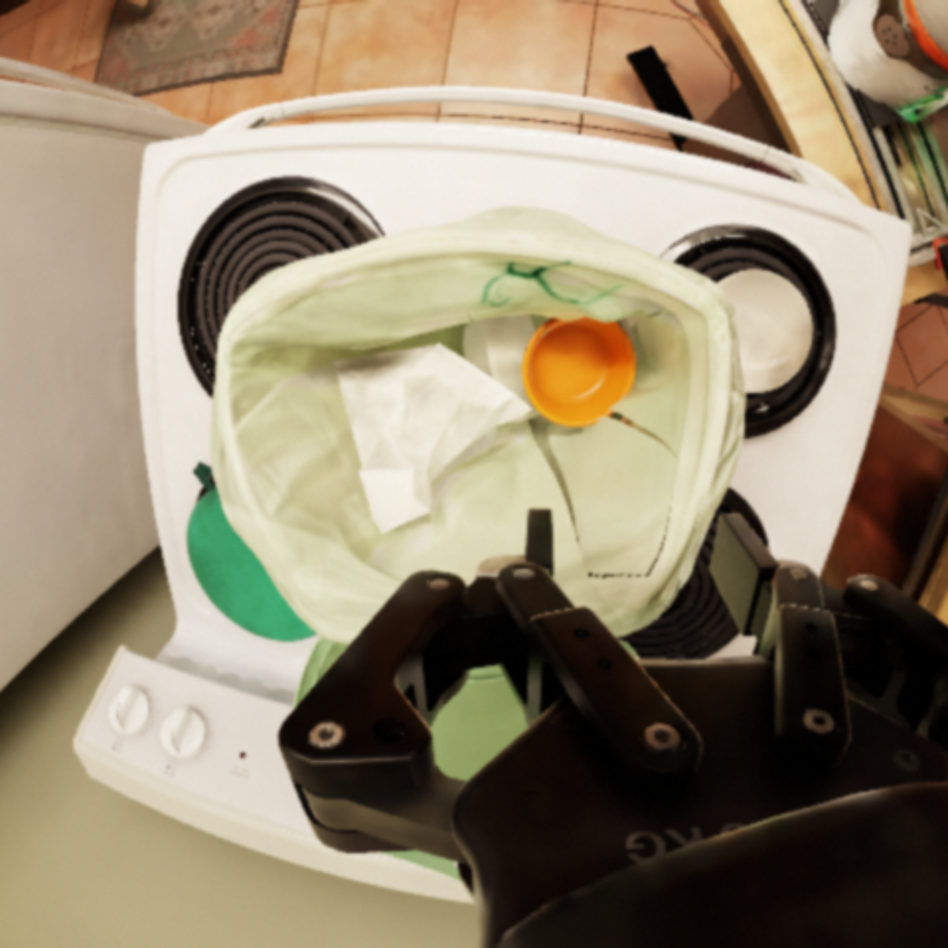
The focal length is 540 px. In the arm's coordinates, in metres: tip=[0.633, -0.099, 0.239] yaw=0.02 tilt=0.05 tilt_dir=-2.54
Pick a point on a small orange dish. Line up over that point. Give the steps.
Small orange dish: at (587, 376)
Spot straight below the gripper: (597, 384)
Error right in the picture: about -0.007 m
Error up in the picture: about 0.006 m
Picture right, in the arm's axes = (cos(yaw), sin(yaw)) = (cos(0.02), sin(0.02)) = (1.000, 0.020)
Picture up, in the arm's axes = (-sin(yaw), cos(yaw)) = (-0.020, 1.000)
Move = error right * picture right + error up * picture up = -0.007 * (1.000, 0.020) + 0.006 * (-0.020, 1.000) = (-0.007, 0.006) m
Target = tip + move = (0.633, -0.099) + (-0.007, 0.006) = (0.626, -0.093) m
Distance to move = sqrt((-0.007)^2 + 0.006^2) = 0.009 m
Already lined up (within 0.02 m)? 0.009 < 0.02, so yes
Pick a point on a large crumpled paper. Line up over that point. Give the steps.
Large crumpled paper: at (425, 405)
Spot straight below the gripper: (597, 384)
Error right in the picture: about -0.108 m
Error up in the picture: about -0.006 m
Picture right, in the arm's axes = (cos(yaw), sin(yaw)) = (cos(0.02), sin(0.02)) = (1.000, 0.020)
Picture up, in the arm's axes = (-sin(yaw), cos(yaw)) = (-0.020, 1.000)
Move = error right * picture right + error up * picture up = -0.108 * (1.000, 0.020) + (-0.006) * (-0.020, 1.000) = (-0.108, -0.008) m
Target = tip + move = (0.633, -0.099) + (-0.108, -0.008) = (0.525, -0.107) m
Distance to move = sqrt((-0.108)^2 + (-0.008)^2) = 0.108 m
Already lined up (within 0.02 m)? 0.108 >= 0.02, so no
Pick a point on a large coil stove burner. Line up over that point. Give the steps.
Large coil stove burner: at (275, 257)
Spot straight below the gripper: (597, 384)
Error right in the picture: about -0.283 m
Error up in the picture: about 0.096 m
Picture right, in the arm's axes = (cos(yaw), sin(yaw)) = (cos(0.02), sin(0.02)) = (1.000, 0.020)
Picture up, in the arm's axes = (-sin(yaw), cos(yaw)) = (-0.020, 1.000)
Move = error right * picture right + error up * picture up = -0.283 * (1.000, 0.020) + 0.096 * (-0.020, 1.000) = (-0.285, 0.090) m
Target = tip + move = (0.633, -0.099) + (-0.285, 0.090) = (0.348, -0.009) m
Distance to move = sqrt((-0.285)^2 + 0.090^2) = 0.299 m
Already lined up (within 0.02 m)? 0.299 >= 0.02, so no
